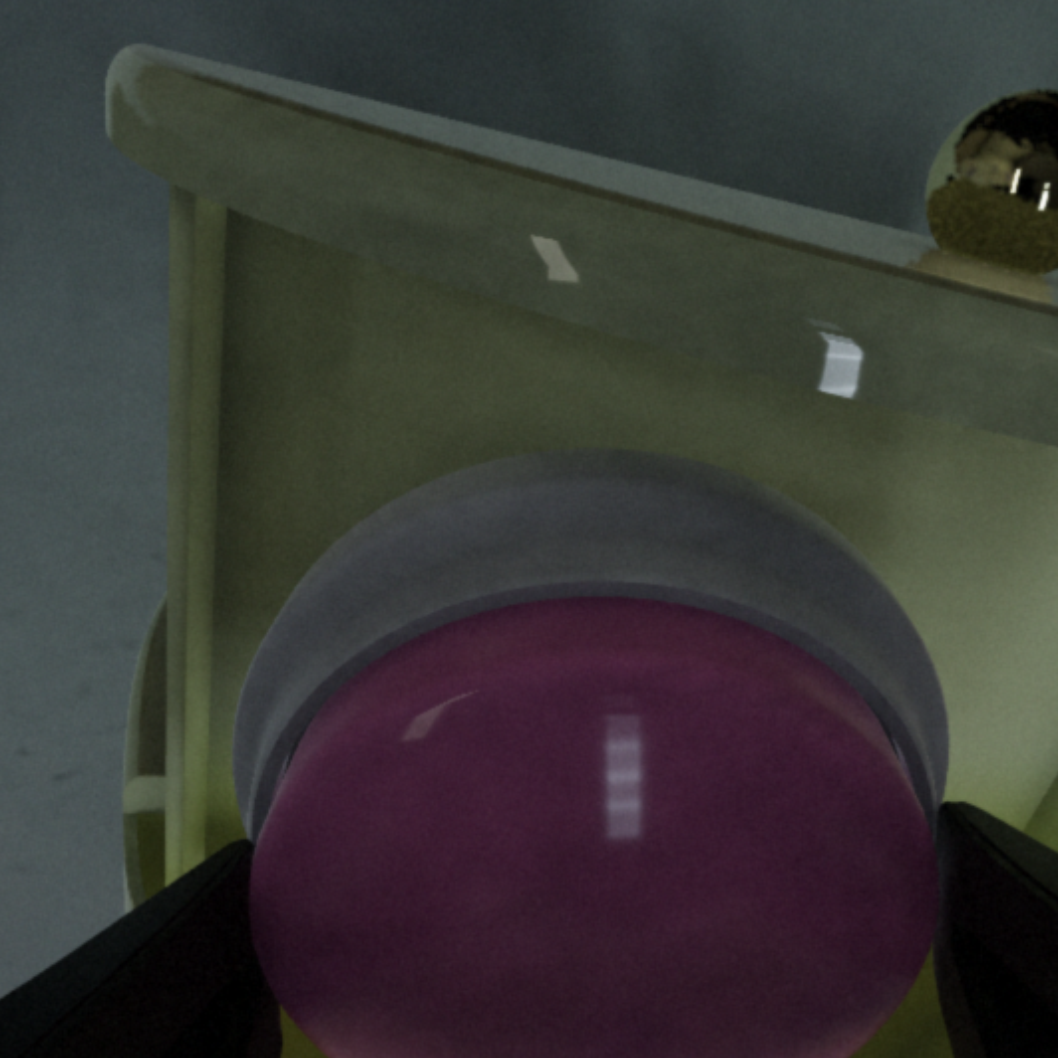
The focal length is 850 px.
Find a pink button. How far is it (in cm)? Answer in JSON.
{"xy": [466, 776], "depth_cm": 7.2}
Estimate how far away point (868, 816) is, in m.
0.076
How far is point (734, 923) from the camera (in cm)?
7.6
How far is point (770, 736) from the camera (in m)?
0.072
